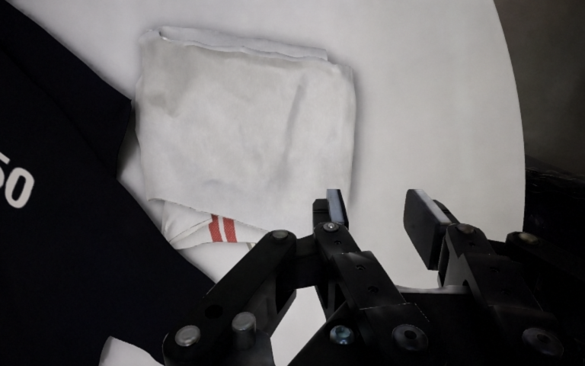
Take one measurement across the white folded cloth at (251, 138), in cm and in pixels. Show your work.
True size ≈ 18.1 cm
Edges: (137, 137), (354, 140)
Size in the image = √((354 - 137)² + (140 - 137)²) = 217 px
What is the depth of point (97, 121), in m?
0.283
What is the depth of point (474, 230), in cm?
11.9
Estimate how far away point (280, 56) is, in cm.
23.5
